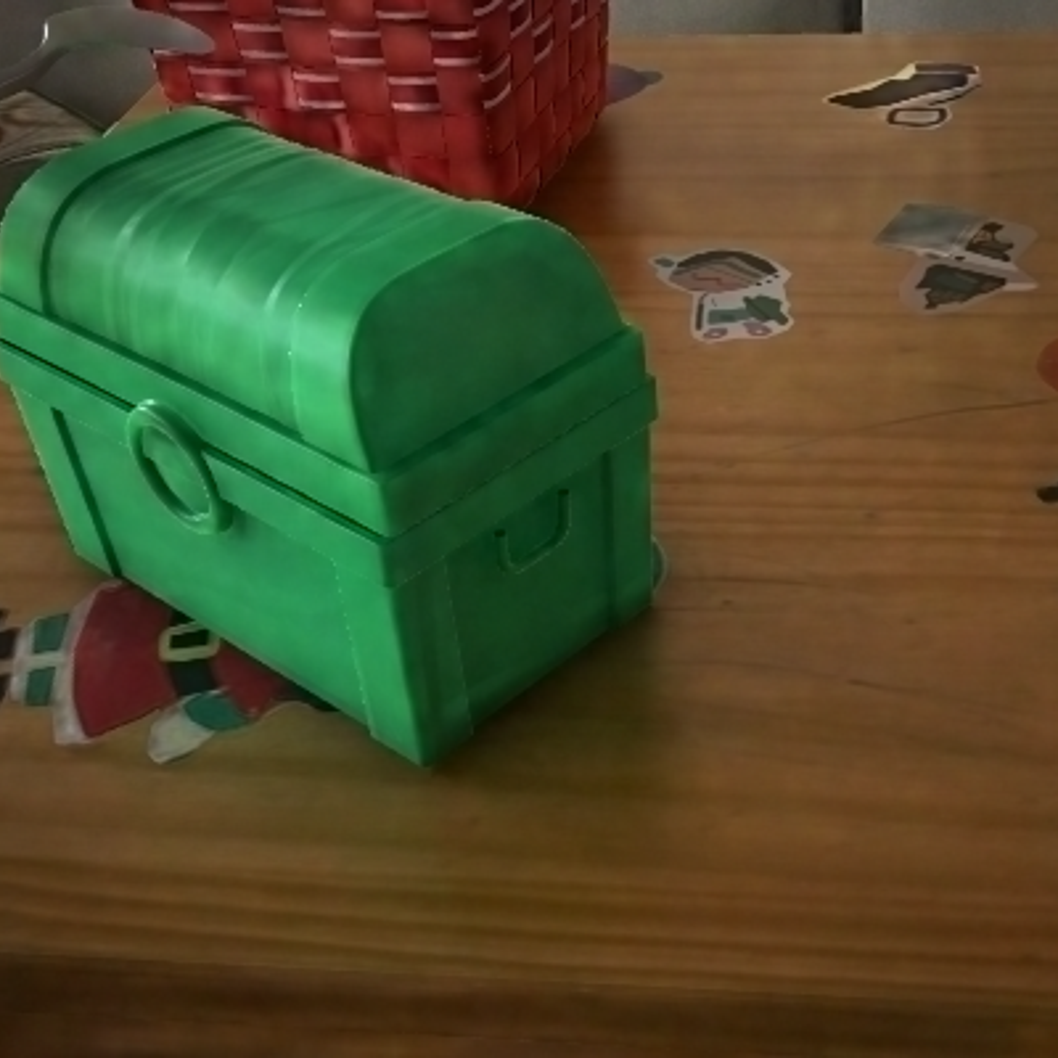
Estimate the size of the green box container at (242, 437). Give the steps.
Actual size ~ 16.2 cm
Edge pixels: (12, 201), (653, 598)
Apparent size = sqrt((653 - 12)**2 + (598 - 201)**2) = 754 px
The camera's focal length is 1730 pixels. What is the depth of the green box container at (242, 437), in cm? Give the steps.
Depth = focal length * actual size / apparent size = 1730 * 16.2 / 754 = 37.2 cm
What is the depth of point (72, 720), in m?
0.376
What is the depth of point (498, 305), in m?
0.334
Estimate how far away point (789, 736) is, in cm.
36.1
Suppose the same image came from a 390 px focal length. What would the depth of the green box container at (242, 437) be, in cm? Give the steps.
Depth = focal length * actual size / apparent size = 390 * 16.2 / 754 = 8.4 cm
